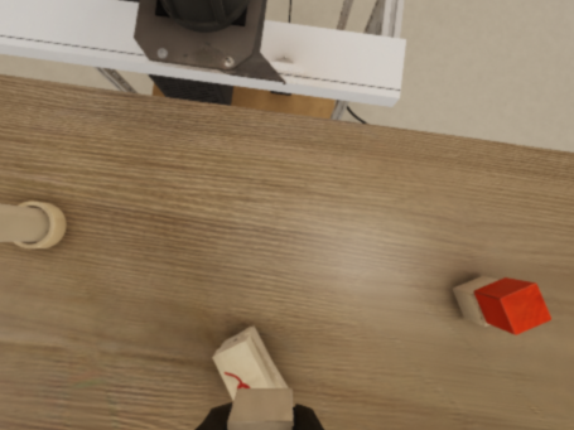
The gap from the gripper tips to the beige cylinder at x=3, y=220 is around 9.0 in.
To grasp the red cube at x=519, y=312, the jaws have to slide right.
In the gripper frame, the vertical correction needed to align with the red cube at x=519, y=312 is 1.7 in up.
